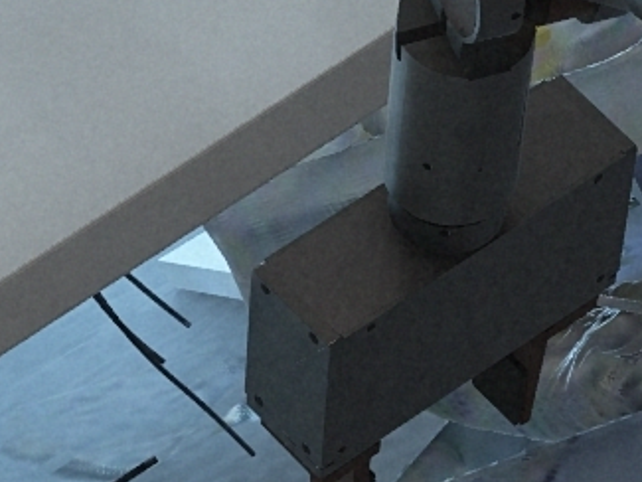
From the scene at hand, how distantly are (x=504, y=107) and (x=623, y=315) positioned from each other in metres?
2.04

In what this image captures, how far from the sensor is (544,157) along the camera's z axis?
6.250 ft

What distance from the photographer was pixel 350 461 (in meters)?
1.93

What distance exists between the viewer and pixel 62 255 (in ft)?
6.56

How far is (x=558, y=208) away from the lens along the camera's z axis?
189.9cm

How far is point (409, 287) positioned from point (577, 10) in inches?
5.59

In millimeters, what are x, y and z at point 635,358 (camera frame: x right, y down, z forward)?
(224, 84, 3803)

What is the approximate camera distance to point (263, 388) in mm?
1915

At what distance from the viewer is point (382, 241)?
1.88 meters

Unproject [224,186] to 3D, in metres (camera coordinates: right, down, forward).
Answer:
(-0.037, -0.021, 2.030)

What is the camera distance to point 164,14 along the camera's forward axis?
2.29 meters

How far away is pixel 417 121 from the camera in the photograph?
5.970 feet

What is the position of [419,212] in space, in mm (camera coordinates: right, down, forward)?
(34, -10, 1857)

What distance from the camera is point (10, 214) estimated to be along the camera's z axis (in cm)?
208.1
